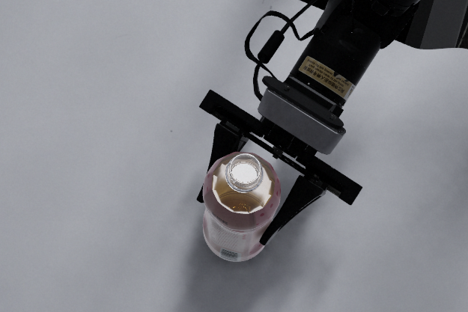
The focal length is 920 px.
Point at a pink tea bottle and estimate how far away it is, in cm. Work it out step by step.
Location: (251, 179)
Opposite edges: (205, 206), (277, 206)
Span in pixels = 277 - 205 = 72 px
True span ~ 6.0 cm
Depth = focal length * true span / span in pixels = 920 * 6.0 / 72 = 76.7 cm
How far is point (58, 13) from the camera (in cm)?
103.7
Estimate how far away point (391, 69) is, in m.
1.008
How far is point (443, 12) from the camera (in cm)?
150.0
